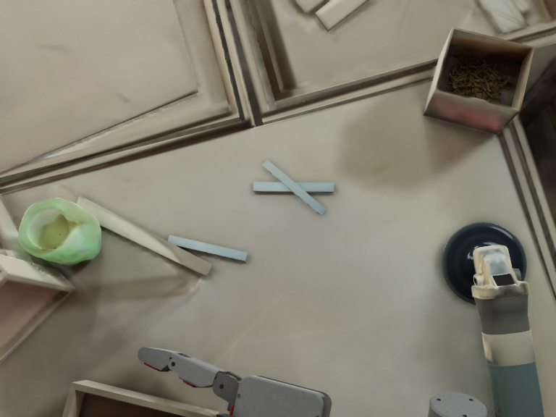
**Question:** What distance separates the small open box @ (x=439, y=103) from the camera in mm? Digits only.
**Answer:** 891

**Question:** How far back from the lens is the point at (x=142, y=365) in mm? Digits only.
**Answer:** 897

**Question:** Estimate the camera's range to the pale blue strip @ (x=297, y=192). Use mm. Digits only.
**Answer:** 924

**Question:** Which is the more distant of the point at (x=470, y=19) and the point at (x=173, y=412)?
**Answer:** point at (x=470, y=19)

**Question:** Range to the green cup @ (x=77, y=242) in mm? Digits only.
**Answer:** 851

**Question:** From where this photo was taken, how far away is the flat wooden stick @ (x=117, y=224) in mm? Digits only.
**Answer:** 935

